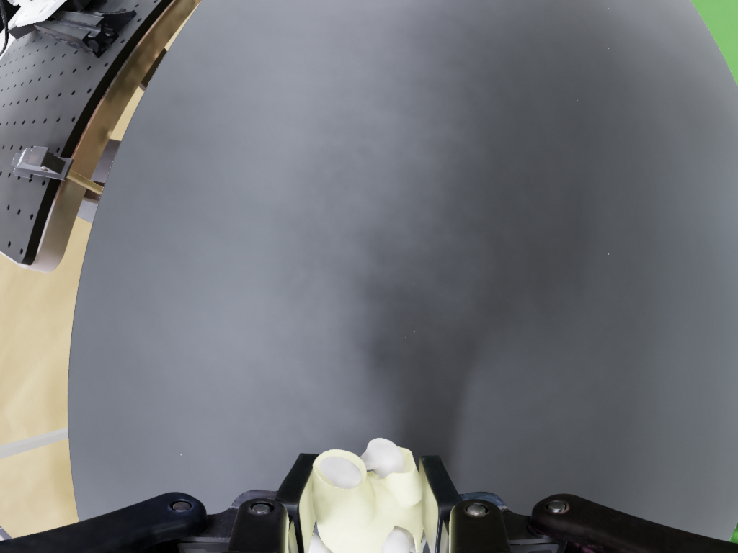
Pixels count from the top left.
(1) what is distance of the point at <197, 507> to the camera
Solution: About 5.5 cm from the camera.
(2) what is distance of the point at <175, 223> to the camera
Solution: About 17.8 cm from the camera.
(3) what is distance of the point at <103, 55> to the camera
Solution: About 19.4 cm from the camera.
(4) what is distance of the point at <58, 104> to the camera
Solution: About 18.8 cm from the camera.
